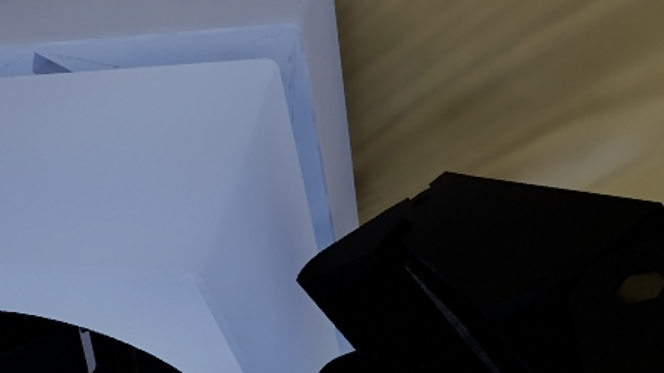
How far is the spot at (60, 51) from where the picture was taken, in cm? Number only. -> 12.7
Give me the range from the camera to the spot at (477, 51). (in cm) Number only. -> 17.1
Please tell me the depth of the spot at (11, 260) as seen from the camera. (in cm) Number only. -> 6.0
